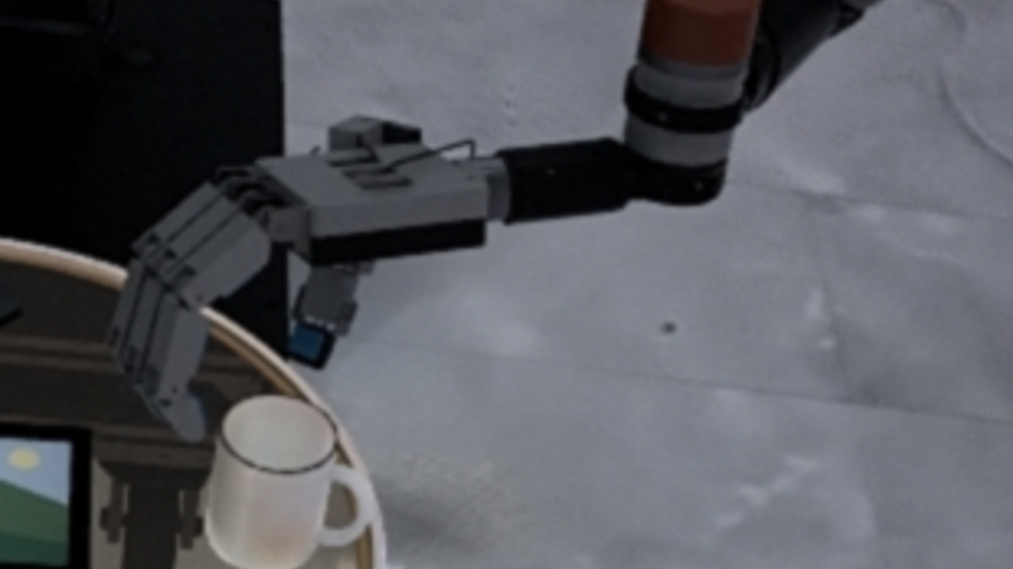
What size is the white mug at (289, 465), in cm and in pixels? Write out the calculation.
Real span ≈ 11.4 cm
Edges: (289, 396), (289, 568)
Span in the image = 568 - 396 = 172 px
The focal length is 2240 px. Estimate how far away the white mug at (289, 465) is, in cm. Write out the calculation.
Distance from the camera = focal length * real span / span in the image = 2240 * 11.4 / 172 = 148.5 cm
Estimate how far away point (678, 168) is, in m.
1.398
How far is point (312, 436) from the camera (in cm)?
149.4
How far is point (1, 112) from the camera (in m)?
2.002
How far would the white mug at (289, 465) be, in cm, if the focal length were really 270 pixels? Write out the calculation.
Distance from the camera = focal length * real span / span in the image = 270 * 11.4 / 172 = 17.9 cm
